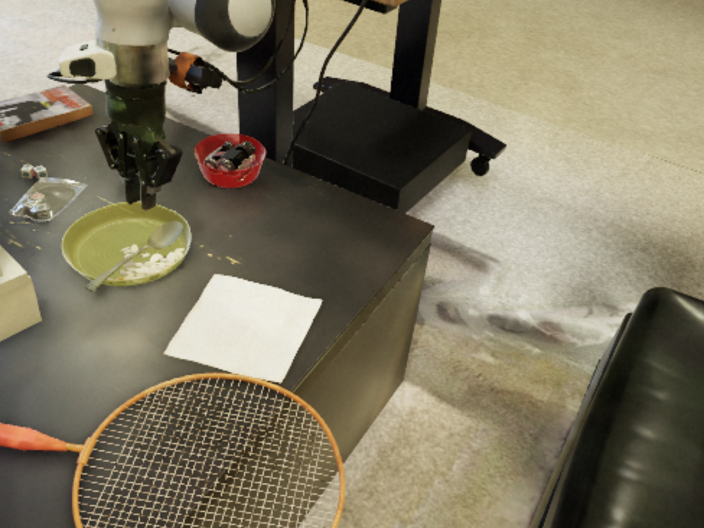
Does the white napkin located at (269,316) or the small clear plastic bag located at (64,192) sit farther from the camera? Format: JSON
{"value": "small clear plastic bag"}

Does the point at (32,26) or the red bowl located at (250,173) sit farther from the camera? Format: JSON
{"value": "point at (32,26)"}

Does the paperback book located at (33,106) or the yellow-green plate located at (84,247) sit farther from the camera? Format: JSON
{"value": "paperback book"}

Does the point at (69,452) or the point at (26,172) sit farther from the camera? Format: JSON
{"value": "point at (26,172)"}

Does the point at (352,196) or the point at (677,182) sit farther from the camera? Format: JSON
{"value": "point at (677,182)"}

